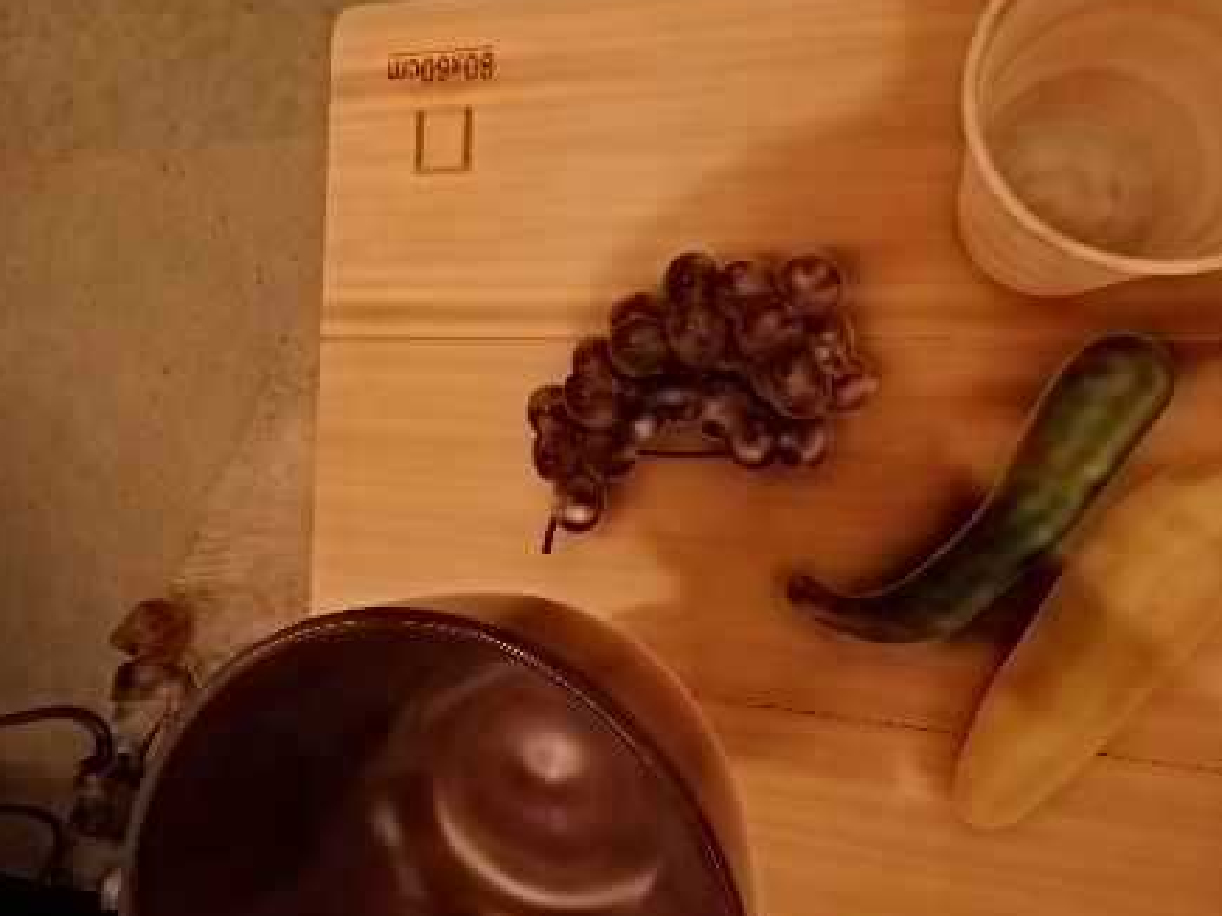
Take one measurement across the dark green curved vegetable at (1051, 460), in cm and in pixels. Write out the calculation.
Physical size ≈ 14.2 cm
Opposite edges: (837, 631), (1173, 365)
Size in the image = √((1173 − 837)² + (631 − 365)²) = 429 px
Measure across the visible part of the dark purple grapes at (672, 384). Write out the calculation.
Physical size ≈ 13.1 cm
Opposite edges: (531, 429), (853, 327)
Size in the image = √((853 − 531)² + (429 − 327)²) = 338 px
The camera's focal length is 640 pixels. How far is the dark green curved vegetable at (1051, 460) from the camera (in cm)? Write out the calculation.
Distance = focal length × physical size / size in the image = 640 × 14.2 / 429 = 21.2 cm
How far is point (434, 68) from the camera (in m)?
0.29
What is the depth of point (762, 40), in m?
0.26
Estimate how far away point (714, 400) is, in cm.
24.0
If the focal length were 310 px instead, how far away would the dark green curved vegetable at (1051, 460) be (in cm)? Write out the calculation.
Distance = focal length × physical size / size in the image = 310 × 14.2 / 429 = 10.3 cm
